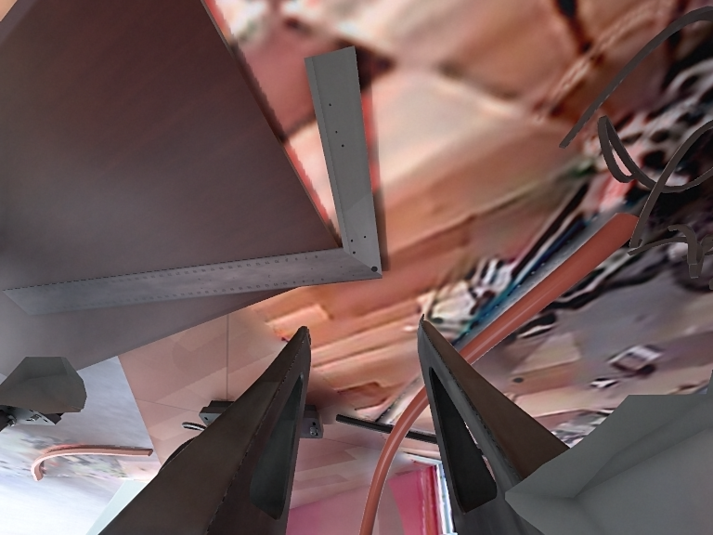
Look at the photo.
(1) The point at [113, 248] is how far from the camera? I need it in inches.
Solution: About 8.4 in
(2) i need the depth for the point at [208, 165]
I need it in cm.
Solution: About 17.1 cm
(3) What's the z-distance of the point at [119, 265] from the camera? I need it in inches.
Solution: About 8.8 in
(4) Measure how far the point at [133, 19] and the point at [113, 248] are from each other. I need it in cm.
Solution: About 19.0 cm
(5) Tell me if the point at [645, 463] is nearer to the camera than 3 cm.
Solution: Yes
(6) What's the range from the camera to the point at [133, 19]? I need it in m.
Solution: About 0.131 m
